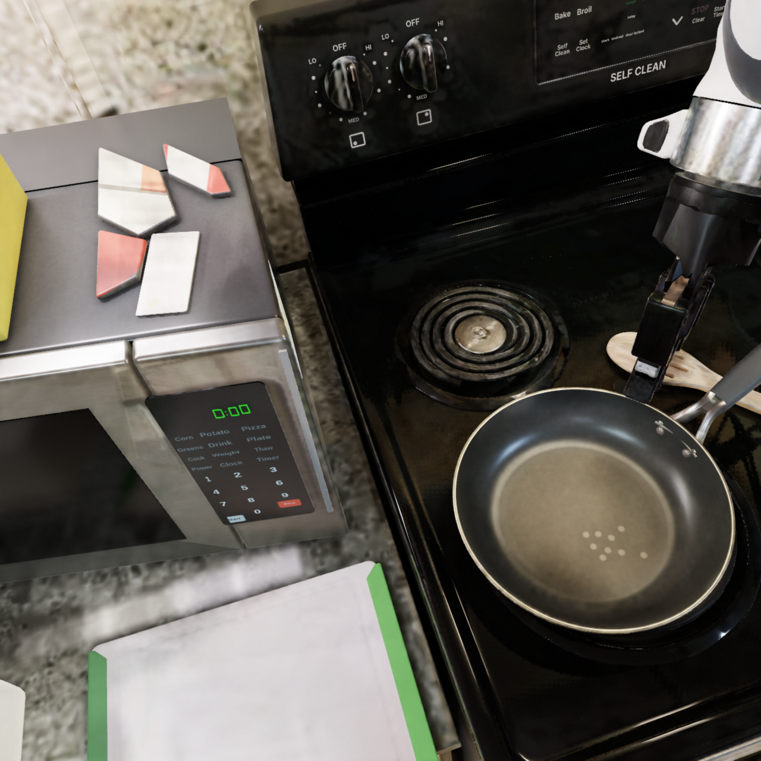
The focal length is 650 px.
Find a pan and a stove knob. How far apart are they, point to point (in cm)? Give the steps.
Pan: at (605, 472), depth ≈ 56.0 cm
Stove knob: at (355, 89), depth ≈ 58.6 cm
Offset across the image ≈ 40.7 cm
Depth offset = 58.6 - 56.0 = 2.6 cm
Straight-line distance = √(offset across the image² + depth offset²) = √(40.7² + 2.6²) = 40.8 cm
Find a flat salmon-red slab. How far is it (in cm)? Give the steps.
Pixel: (112, 279)
Opposite edges: (97, 265), (142, 266)
Span in pixels = √((142 - 97)² + (266 - 265)²) = 45 px
Actual span ≈ 3.4 cm
Distance from the camera = focal length × actual span / span in pixels = 650 × 3.4 / 45 = 49.1 cm
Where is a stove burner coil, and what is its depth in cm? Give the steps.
Pixel: (471, 334)
Opposite edges: (412, 347), (549, 320)
Span in pixels = √((549 - 412)² + (347 - 320)²) = 140 px
Actual span ≈ 14.8 cm
Distance from the camera = focal length × actual span / span in pixels = 650 × 14.8 / 140 = 68.7 cm
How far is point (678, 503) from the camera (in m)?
0.532
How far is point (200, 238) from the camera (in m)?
0.479
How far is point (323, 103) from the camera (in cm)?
62.2
